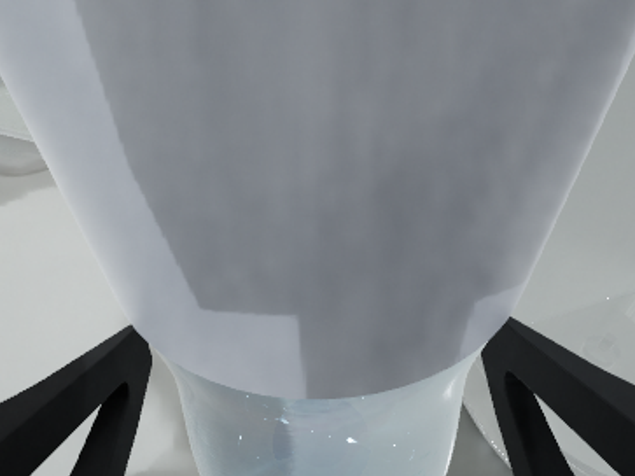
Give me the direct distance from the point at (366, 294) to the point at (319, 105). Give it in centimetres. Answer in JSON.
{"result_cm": 2.3}
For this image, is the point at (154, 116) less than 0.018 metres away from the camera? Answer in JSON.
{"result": false}
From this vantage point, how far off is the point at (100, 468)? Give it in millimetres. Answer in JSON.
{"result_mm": 95}
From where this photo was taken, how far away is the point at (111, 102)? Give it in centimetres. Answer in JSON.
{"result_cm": 3.5}
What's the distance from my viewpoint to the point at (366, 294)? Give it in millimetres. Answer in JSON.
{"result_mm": 48}
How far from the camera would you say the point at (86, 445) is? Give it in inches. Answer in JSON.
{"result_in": 3.8}
